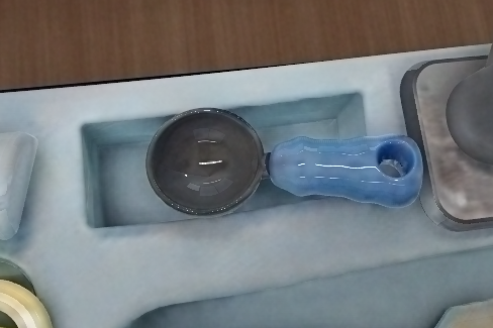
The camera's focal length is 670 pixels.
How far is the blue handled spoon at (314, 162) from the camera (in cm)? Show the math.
Real size ~ 8.6 cm
Edges: (145, 162), (422, 162)
Size in pixels = 422 - 145 = 277 px
Distance = focal length * real size / size in pixels = 670 * 8.6 / 277 = 20.8 cm
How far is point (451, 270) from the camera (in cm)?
27.1
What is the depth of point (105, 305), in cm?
20.0
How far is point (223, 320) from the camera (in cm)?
25.7
